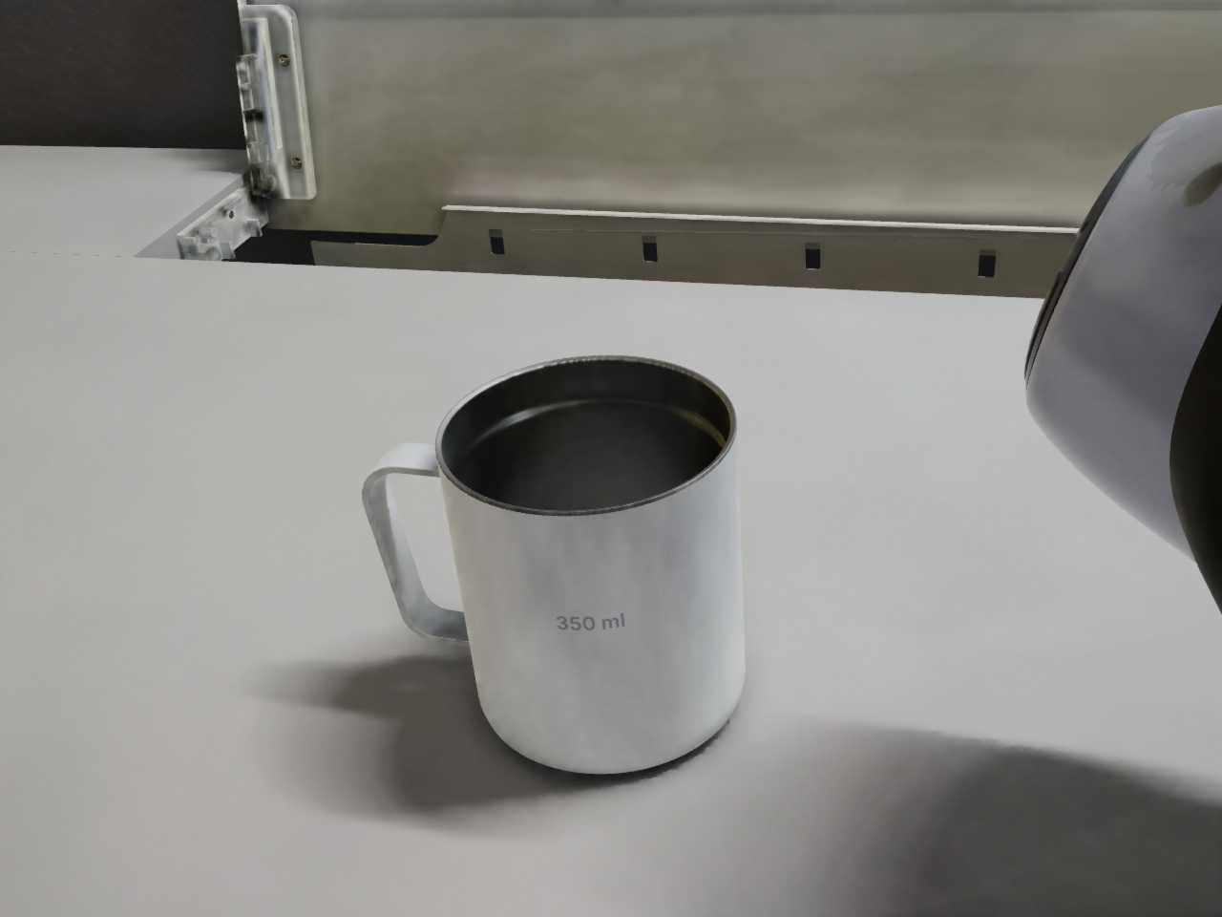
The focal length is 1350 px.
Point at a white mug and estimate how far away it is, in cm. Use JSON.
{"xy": [593, 645], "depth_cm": 36.1}
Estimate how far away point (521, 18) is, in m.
0.794
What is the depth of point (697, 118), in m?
0.786
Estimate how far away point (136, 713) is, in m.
0.432
